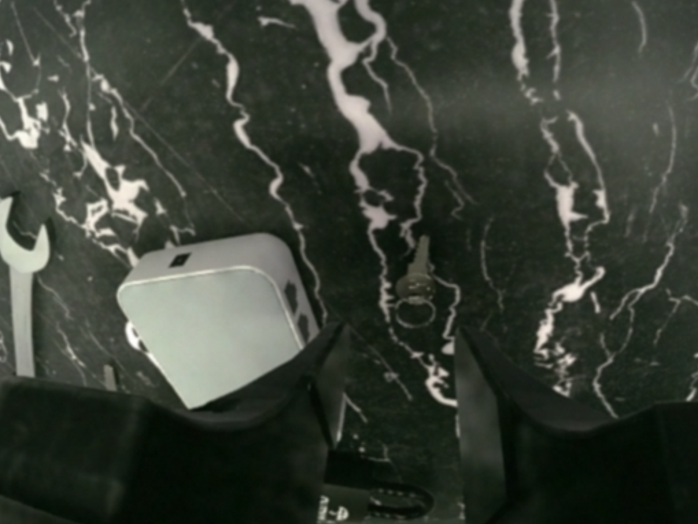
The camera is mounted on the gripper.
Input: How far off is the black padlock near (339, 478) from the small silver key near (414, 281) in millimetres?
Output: approximately 130 mm
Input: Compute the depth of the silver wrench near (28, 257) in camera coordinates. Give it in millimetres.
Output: approximately 185 mm
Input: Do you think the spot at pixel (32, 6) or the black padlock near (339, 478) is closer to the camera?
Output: the spot at pixel (32, 6)
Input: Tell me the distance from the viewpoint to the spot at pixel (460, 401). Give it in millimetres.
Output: approximately 131 mm
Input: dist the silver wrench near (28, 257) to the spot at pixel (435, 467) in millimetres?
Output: approximately 244 mm
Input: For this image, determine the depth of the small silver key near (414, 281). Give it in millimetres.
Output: approximately 171 mm
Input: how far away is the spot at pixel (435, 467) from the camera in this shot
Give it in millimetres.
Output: approximately 249 mm
